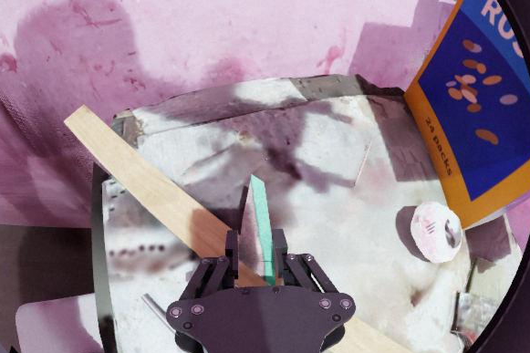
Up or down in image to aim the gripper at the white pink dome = down
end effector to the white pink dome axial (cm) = 2.0
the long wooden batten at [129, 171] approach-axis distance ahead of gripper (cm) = 9.7
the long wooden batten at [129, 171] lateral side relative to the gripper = left
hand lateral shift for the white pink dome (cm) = right by 18.6
